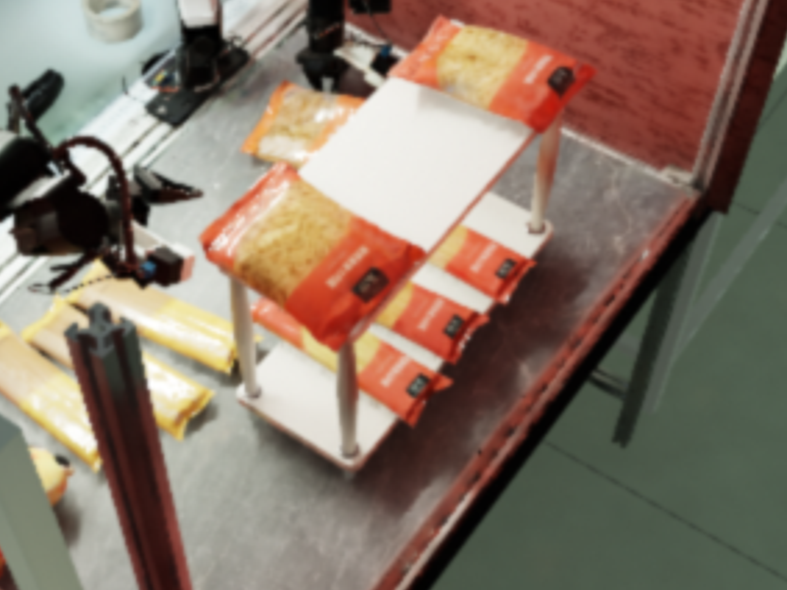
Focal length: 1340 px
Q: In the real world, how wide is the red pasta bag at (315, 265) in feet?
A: 0.5 ft
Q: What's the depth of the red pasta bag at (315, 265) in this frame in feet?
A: 4.9 ft
